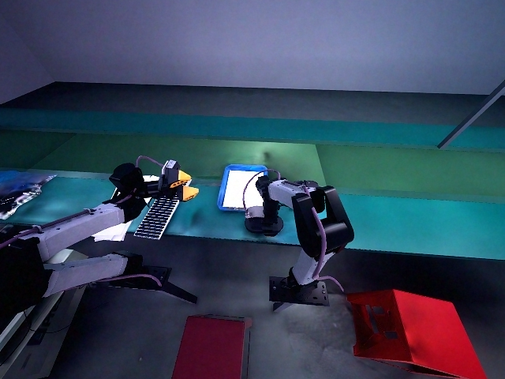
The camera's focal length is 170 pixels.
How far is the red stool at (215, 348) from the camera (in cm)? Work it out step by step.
Physical size ≈ 27.6 cm
Edges: (180, 345), (242, 351)
Apparent size = √((242 − 180)² + (351 − 345)²) = 62 px
Distance from the camera = focal length × physical size ÷ apparent size = 170 × 27.6 ÷ 62 = 75.7 cm
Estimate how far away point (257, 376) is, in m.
0.977
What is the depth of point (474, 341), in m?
1.074
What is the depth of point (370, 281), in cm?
129.5
